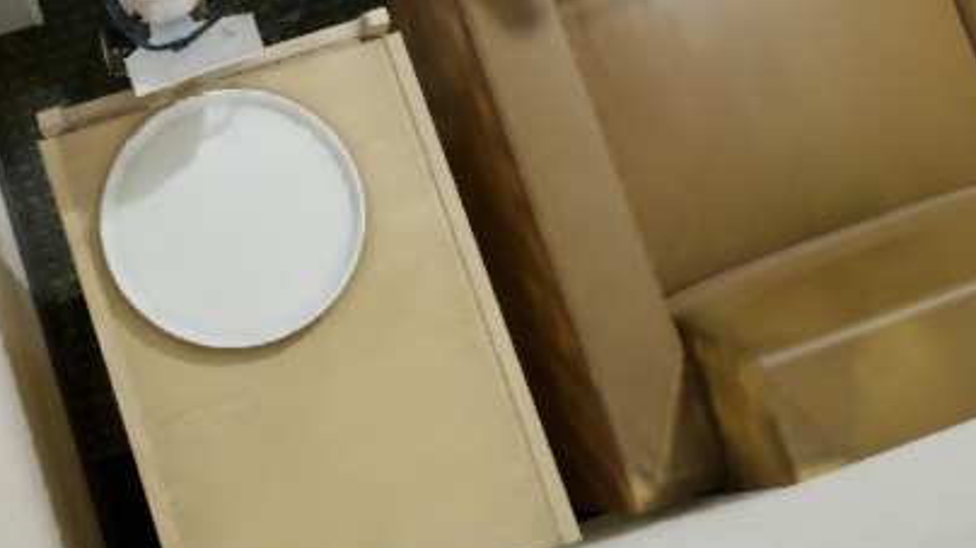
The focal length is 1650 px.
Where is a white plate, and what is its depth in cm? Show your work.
Pixel: (206, 240)
Opposite edges: (139, 311), (324, 125)
Span in pixels = √((324 - 139)² + (311 - 125)²) = 262 px
True span ≈ 26.5 cm
Distance from the camera = focal length · true span / span in pixels = 1650 · 26.5 / 262 = 166.9 cm
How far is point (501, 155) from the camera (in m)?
1.822
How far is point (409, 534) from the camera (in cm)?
161.6
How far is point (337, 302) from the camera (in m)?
1.666
